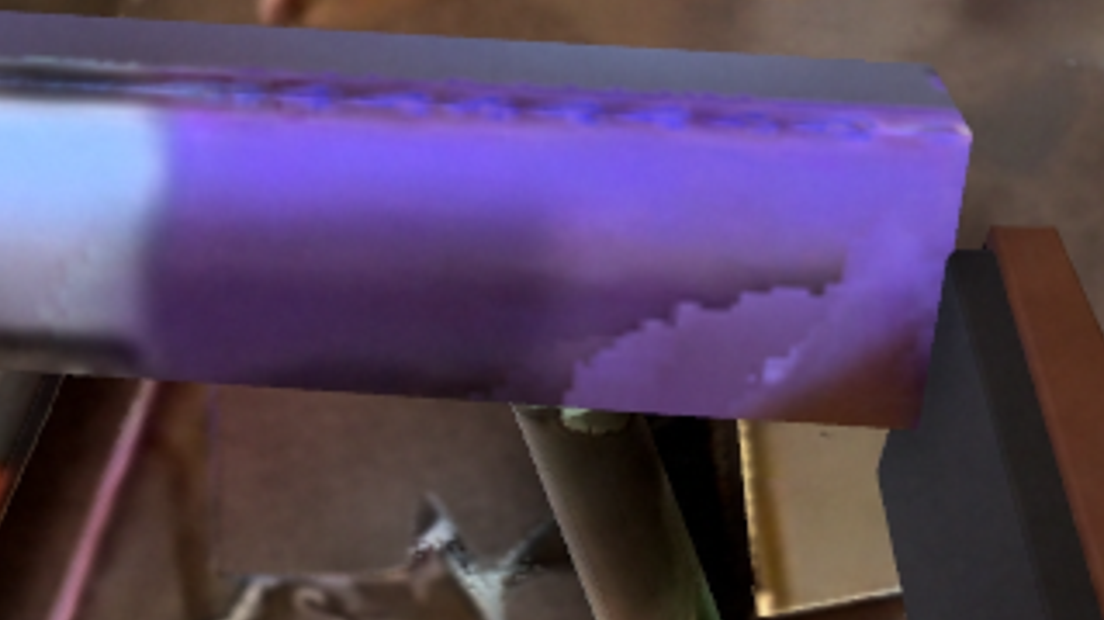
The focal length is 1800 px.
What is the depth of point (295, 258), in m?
0.115
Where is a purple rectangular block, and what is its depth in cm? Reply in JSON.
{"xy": [545, 271], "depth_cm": 11.6}
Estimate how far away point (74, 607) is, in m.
0.247
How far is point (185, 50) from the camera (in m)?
0.115
